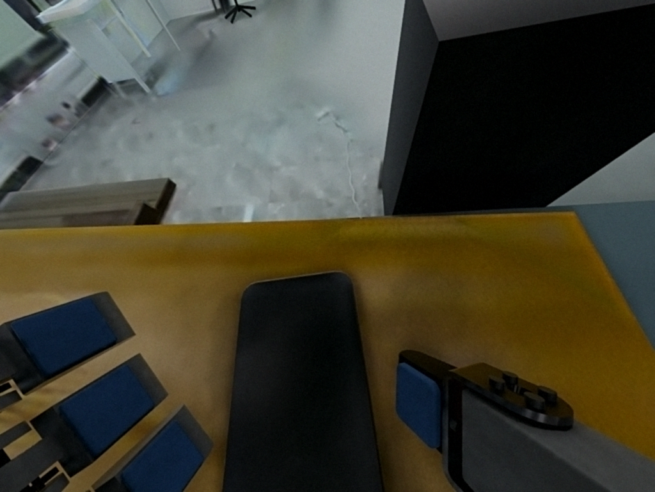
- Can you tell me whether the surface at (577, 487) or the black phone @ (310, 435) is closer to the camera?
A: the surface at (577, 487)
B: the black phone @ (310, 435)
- A
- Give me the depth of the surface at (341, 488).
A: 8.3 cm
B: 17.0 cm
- A
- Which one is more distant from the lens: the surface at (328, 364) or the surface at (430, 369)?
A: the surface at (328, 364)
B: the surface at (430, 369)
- A
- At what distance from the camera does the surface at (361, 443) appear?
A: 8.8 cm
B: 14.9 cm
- A
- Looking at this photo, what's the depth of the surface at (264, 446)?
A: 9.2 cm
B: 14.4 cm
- A
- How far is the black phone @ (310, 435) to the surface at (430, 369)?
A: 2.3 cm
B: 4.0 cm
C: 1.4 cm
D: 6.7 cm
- D
